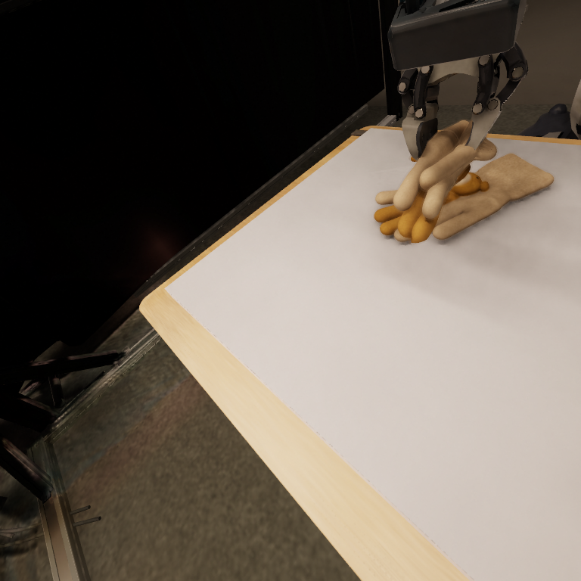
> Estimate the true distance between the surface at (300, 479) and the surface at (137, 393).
1093 mm
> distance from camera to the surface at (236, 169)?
1344 mm
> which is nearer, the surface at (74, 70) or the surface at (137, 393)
the surface at (74, 70)
